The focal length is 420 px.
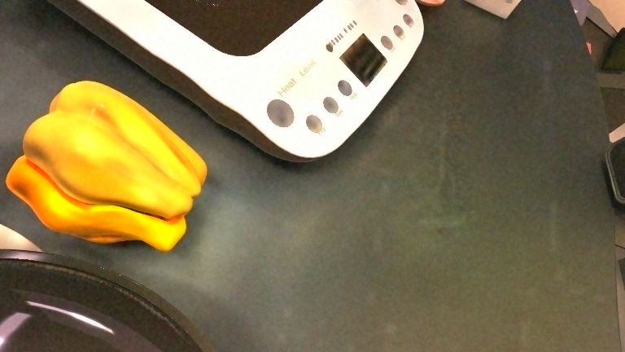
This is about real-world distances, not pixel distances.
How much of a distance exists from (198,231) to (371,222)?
0.252ft

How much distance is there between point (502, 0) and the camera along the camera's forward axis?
0.314m

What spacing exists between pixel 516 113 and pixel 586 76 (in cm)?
9.8

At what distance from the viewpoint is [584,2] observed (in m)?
0.805

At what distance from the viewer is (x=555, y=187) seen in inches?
9.51

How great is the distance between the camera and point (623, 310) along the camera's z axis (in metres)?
0.210

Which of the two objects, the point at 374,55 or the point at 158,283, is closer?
the point at 158,283

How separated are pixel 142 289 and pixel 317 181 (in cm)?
11.4

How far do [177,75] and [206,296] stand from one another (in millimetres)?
87

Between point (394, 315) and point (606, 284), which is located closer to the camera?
point (394, 315)

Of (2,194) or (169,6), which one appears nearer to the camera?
(2,194)

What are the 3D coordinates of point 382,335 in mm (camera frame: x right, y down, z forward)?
(28, 63, 166)

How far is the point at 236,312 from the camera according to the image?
15.5 centimetres

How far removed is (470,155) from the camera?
0.235 metres

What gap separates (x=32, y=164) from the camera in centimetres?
12.4

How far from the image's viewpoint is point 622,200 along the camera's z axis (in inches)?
9.36

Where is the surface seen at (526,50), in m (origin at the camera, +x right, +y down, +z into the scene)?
(0.159, -0.093, 0.312)
